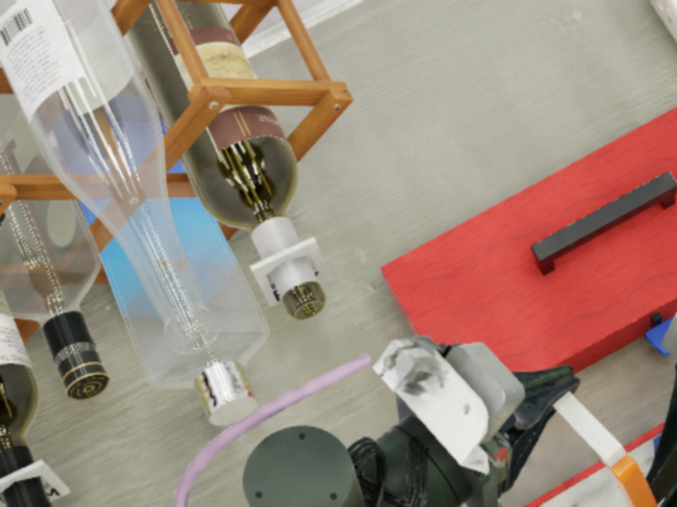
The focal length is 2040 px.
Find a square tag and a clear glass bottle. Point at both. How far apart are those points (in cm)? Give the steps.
Square tag: pixel (325, 275), depth ≈ 143.2 cm
Clear glass bottle: pixel (85, 137), depth ≈ 133.9 cm
Difference across the image ≈ 17.7 cm
Depth difference = 143.2 − 133.9 = 9.3 cm
Distance = √(difference across the image² + depth difference²) = √(17.7² + 9.3²) = 20.0 cm
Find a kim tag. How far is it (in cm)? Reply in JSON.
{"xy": [37, 468], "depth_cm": 141.5}
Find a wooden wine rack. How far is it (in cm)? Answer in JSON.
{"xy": [206, 93], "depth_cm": 136.4}
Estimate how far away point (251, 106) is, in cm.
142.8
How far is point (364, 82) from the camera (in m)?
1.630
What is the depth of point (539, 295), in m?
1.484
